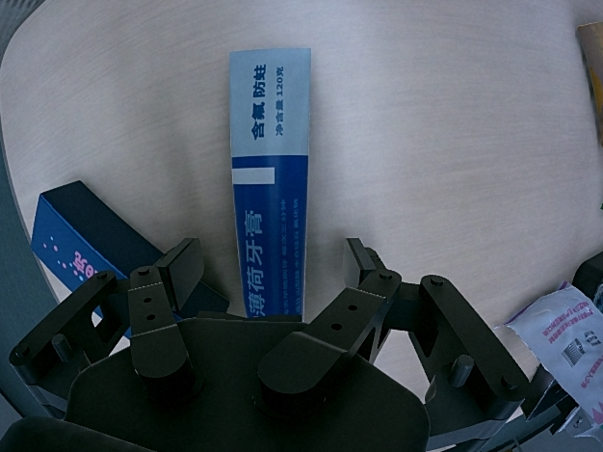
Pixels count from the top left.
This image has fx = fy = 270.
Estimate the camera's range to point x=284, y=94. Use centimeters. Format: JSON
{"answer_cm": 13}

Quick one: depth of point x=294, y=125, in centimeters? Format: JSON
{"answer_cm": 13}

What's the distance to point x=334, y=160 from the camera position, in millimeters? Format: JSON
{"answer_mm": 146}

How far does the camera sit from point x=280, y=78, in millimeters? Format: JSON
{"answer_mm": 125}

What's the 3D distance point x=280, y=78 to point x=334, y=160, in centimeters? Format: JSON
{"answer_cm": 5}

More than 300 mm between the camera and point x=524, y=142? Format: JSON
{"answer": false}

